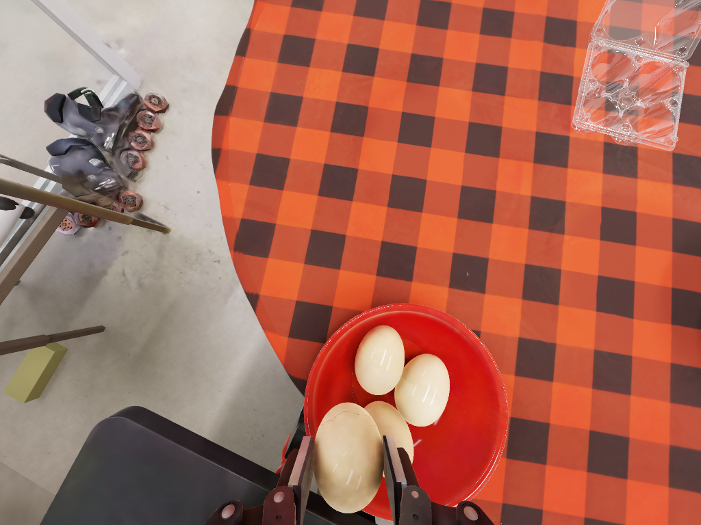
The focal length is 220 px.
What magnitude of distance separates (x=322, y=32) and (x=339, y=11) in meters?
0.038

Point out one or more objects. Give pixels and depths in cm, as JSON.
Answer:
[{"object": "egg", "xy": [350, 459], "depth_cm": 11.7}]

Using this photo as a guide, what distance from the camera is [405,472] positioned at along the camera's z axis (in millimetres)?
114

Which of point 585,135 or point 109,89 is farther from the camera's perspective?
point 109,89

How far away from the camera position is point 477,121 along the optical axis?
0.262 m

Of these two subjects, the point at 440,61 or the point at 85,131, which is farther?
the point at 85,131

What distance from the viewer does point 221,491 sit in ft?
0.652

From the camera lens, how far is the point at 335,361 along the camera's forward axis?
211mm

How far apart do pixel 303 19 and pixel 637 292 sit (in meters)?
0.508

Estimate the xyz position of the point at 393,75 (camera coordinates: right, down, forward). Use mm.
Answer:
(53, -230, 269)

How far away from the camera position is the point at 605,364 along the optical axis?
23.1 cm

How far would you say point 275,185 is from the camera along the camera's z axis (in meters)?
0.252

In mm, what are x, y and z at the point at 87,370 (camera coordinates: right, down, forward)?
(-1120, 459, 930)

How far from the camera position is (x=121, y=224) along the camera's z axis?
1001mm

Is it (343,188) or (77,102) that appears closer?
(343,188)

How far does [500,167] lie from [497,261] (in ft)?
0.367

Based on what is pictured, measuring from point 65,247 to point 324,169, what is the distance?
145.7 cm

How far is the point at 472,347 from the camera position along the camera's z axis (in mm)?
187
